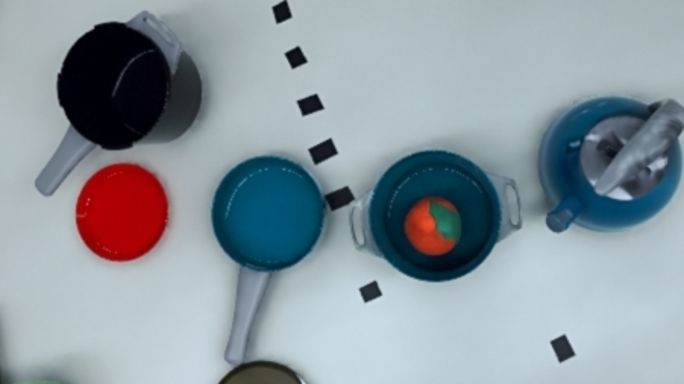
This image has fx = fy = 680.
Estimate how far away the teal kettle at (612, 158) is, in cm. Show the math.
Physical size ≈ 12.0 cm
Opposite edges: (612, 96), (612, 232)
Size in the image = 232 - 96 = 136 px
Depth = focal length · physical size / size in the image = 680 · 12.0 / 136 = 60.0 cm
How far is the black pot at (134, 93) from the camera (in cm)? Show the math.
Physical size ≈ 11.2 cm
Opposite edges: (77, 39), (126, 148)
Size in the image = √((126 - 77)² + (148 - 39)²) = 120 px
Depth = focal length · physical size / size in the image = 680 · 11.2 / 120 = 63.5 cm
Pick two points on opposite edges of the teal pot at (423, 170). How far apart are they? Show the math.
Physical size ≈ 11.5 cm
Opposite edges: (391, 165), (480, 265)
Size in the image = √((480 - 391)² + (265 - 165)²) = 134 px
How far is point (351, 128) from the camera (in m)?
0.674
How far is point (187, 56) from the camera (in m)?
0.666
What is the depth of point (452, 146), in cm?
65.9
